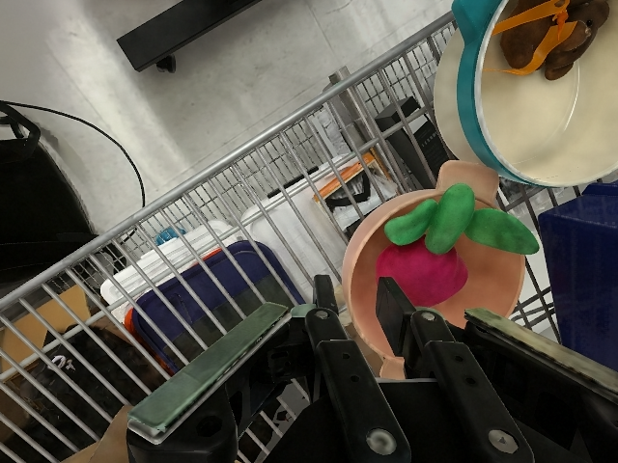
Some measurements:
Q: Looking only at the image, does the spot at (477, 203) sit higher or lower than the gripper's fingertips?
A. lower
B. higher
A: B.
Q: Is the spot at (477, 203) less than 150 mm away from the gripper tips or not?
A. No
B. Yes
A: B.
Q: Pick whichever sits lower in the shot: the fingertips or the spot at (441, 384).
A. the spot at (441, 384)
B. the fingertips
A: A.
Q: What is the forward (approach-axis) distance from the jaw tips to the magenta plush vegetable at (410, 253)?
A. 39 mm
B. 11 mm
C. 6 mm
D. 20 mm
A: A.
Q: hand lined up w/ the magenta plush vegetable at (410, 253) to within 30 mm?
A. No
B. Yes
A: A.
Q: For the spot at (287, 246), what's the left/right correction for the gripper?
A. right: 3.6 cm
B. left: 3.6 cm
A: B.
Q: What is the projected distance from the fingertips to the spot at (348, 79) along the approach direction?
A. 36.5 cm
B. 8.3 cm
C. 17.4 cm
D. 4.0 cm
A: B.
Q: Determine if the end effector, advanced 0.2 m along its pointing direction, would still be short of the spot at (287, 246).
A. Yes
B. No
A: B.
